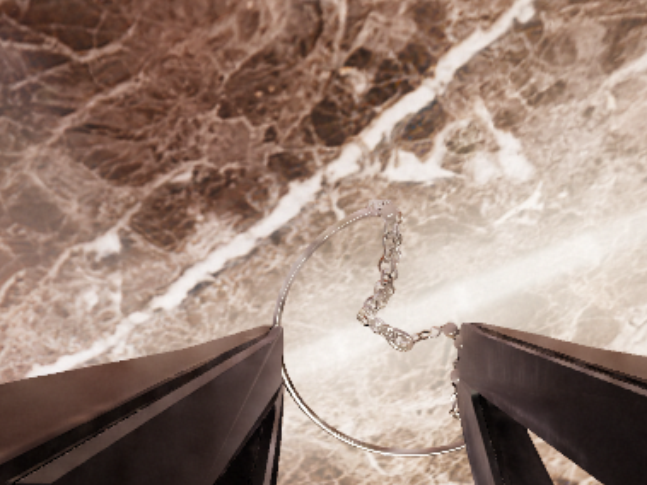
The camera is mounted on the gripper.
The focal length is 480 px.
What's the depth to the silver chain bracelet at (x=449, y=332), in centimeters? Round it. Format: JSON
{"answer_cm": 9}

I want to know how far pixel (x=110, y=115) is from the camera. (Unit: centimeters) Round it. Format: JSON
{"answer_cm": 14}

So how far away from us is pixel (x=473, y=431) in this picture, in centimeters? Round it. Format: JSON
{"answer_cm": 9}

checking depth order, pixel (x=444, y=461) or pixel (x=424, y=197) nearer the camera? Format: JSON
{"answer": "pixel (x=424, y=197)"}

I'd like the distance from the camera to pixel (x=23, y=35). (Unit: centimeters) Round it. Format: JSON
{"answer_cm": 14}

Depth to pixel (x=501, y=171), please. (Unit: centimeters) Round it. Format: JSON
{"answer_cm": 14}

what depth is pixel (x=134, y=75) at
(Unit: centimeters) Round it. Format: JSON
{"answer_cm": 14}

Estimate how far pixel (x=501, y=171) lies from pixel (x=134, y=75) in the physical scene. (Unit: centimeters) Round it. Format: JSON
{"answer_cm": 11}

